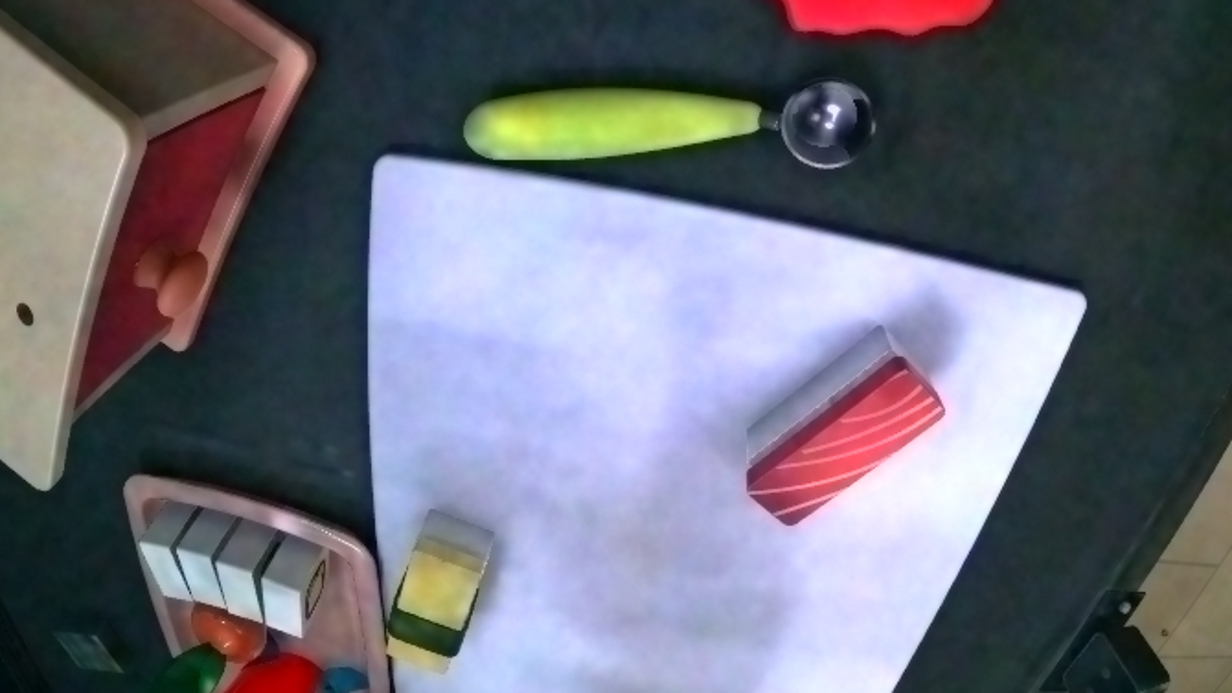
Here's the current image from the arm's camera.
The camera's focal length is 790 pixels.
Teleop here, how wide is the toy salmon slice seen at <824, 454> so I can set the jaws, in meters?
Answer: 0.028
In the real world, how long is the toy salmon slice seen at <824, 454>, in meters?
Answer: 0.076
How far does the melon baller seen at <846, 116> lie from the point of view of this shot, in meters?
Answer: 0.255
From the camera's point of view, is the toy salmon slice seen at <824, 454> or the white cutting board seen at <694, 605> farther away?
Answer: white cutting board
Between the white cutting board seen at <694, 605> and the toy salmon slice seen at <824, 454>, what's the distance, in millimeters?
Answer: 128
